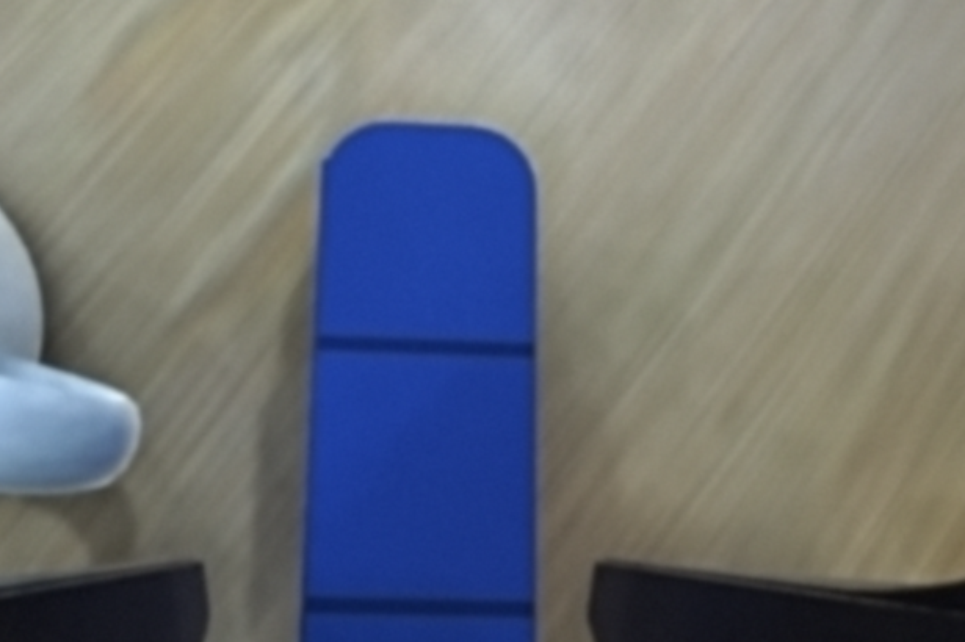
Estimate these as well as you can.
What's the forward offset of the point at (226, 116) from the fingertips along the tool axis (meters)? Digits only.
0.076

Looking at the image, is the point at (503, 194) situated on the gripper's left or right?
right

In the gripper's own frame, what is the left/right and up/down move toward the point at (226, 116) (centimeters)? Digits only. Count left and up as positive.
[+3.5, +5.4]

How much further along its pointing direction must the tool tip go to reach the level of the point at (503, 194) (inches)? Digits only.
0.5

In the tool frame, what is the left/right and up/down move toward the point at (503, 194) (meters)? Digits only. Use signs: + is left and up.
[-0.014, +0.058]

